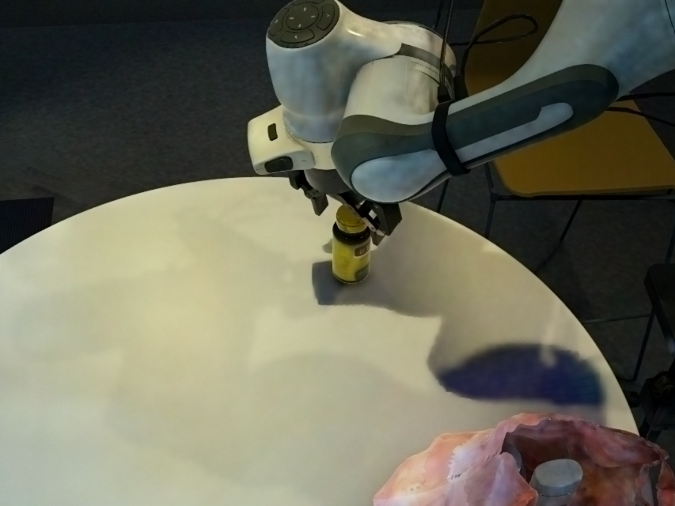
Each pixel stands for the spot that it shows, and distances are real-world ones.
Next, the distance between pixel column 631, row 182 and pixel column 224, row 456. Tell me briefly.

I get 1.22 m.

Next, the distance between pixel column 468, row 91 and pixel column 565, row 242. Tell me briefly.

I get 0.92 m.

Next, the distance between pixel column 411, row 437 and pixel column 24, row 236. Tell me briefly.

I get 2.02 m.

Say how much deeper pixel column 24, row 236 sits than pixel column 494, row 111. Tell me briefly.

Roughly 1.97 m.

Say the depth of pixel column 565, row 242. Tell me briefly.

Depth: 2.70 m.

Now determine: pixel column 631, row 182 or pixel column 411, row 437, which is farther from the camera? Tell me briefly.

Pixel column 631, row 182.

